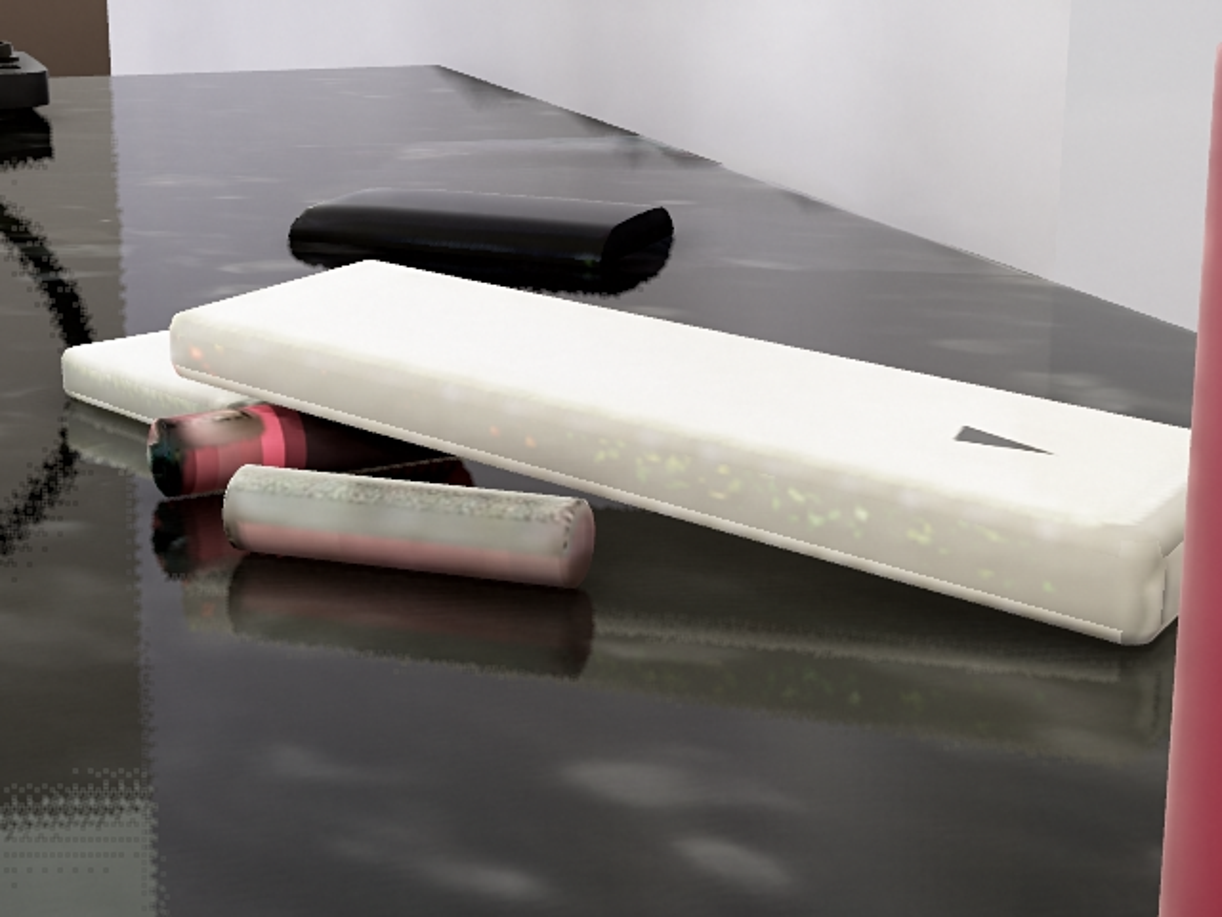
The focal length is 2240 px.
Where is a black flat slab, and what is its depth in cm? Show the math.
Position in the image: (514, 218)
Endpoints: (303, 210), (660, 239)
Apparent size = √((660 − 303)² + (239 − 210)²) = 358 px
Physical size ≈ 7.5 cm
Distance = focal length × physical size / apparent size = 2240 × 7.5 / 358 = 46.9 cm
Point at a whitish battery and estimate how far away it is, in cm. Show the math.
Position in the image: (537, 535)
Endpoints: (223, 503), (593, 545)
Apparent size = √((593 − 223)² + (545 − 503)²) = 372 px
Physical size ≈ 4.4 cm
Distance = focal length × physical size / apparent size = 2240 × 4.4 / 372 = 26.5 cm
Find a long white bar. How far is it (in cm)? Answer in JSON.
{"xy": [827, 426], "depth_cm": 26.3}
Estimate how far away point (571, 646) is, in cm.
23.9
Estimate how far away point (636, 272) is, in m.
0.437
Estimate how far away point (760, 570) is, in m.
0.264
